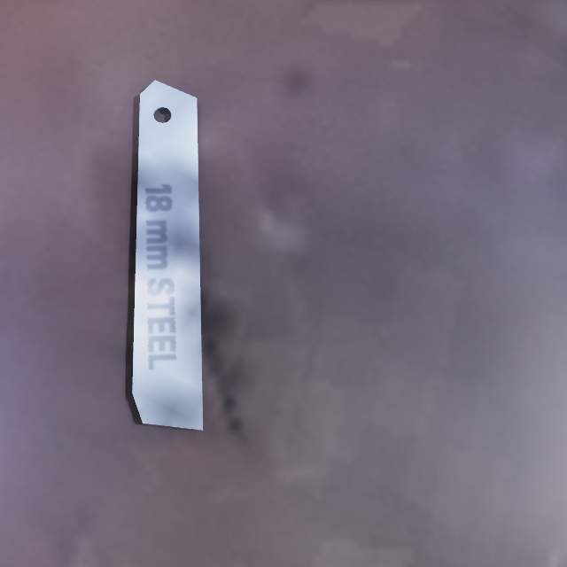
closest between the spot at pixel (488, 282) and the spot at pixel (51, 533) - the spot at pixel (51, 533)
depth reading for the flat silver strip @ (167, 273) - 0.199 m
the spot at pixel (66, 271) vs the spot at pixel (378, 3) nearer - the spot at pixel (66, 271)
Distance (the flat silver strip @ (167, 273), the spot at pixel (100, 174)) - 0.034 m
